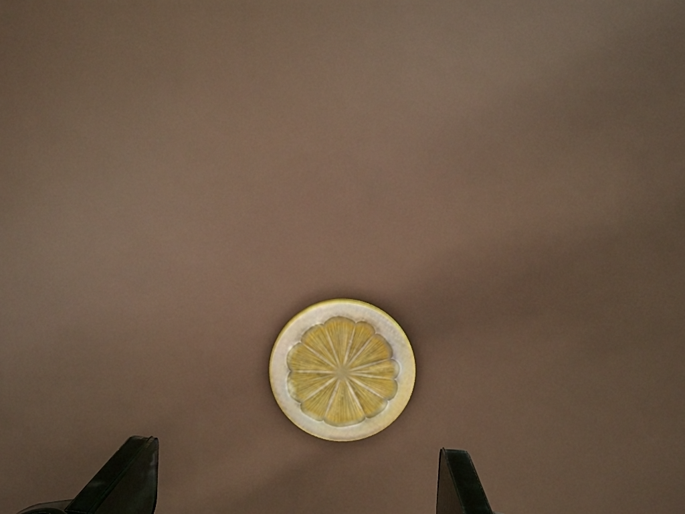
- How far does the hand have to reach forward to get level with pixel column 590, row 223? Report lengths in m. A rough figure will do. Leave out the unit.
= 0.07
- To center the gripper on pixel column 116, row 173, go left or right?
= left
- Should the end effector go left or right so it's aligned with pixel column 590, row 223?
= right
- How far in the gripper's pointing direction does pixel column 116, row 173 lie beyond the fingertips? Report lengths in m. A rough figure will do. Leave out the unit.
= 0.08
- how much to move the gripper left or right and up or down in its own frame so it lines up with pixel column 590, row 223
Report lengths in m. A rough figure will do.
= 0.11 right; 0.06 up
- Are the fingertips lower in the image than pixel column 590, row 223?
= yes
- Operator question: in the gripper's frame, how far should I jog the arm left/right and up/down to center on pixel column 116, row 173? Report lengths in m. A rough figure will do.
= 0.08 left; 0.08 up
